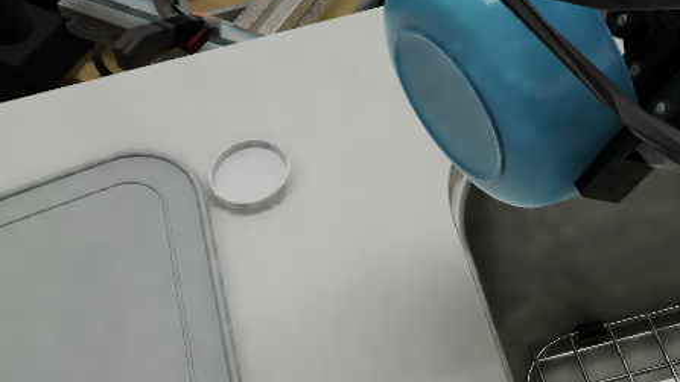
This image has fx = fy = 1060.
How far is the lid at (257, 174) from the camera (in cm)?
56.9
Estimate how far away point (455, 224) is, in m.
0.519
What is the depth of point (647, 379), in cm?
70.3
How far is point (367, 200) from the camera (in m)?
0.536
